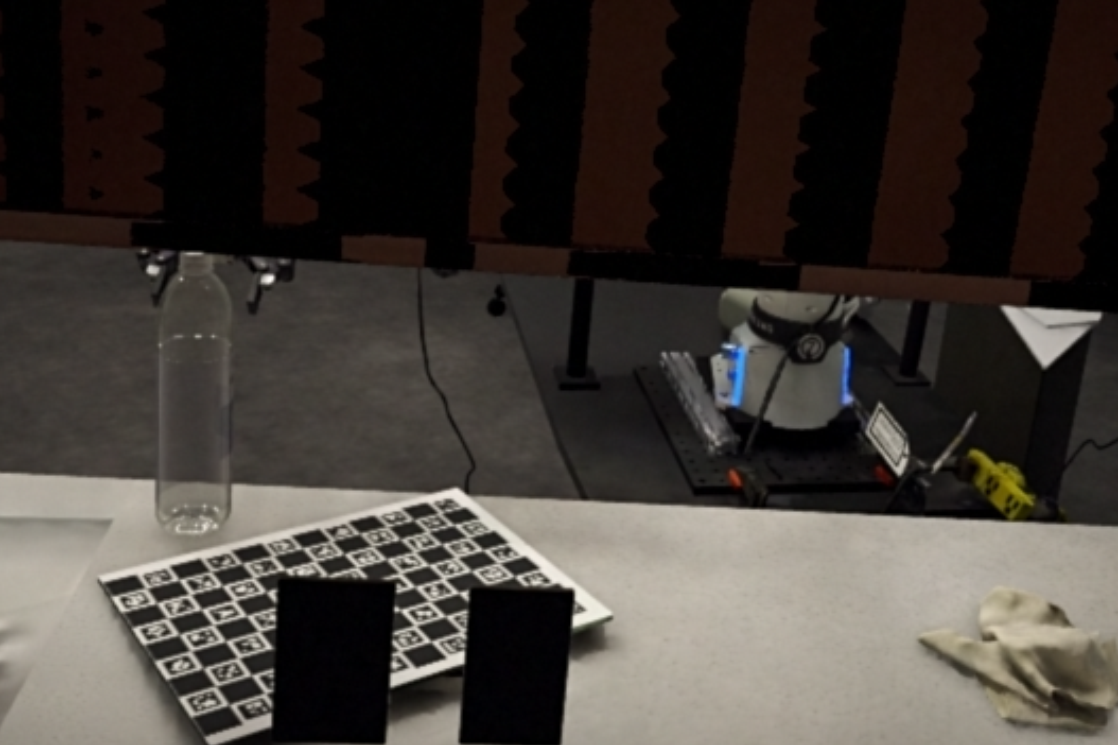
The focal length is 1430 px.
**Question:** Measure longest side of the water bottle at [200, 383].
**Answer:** ~0.27m

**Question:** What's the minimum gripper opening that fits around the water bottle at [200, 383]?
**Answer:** ~0.07m

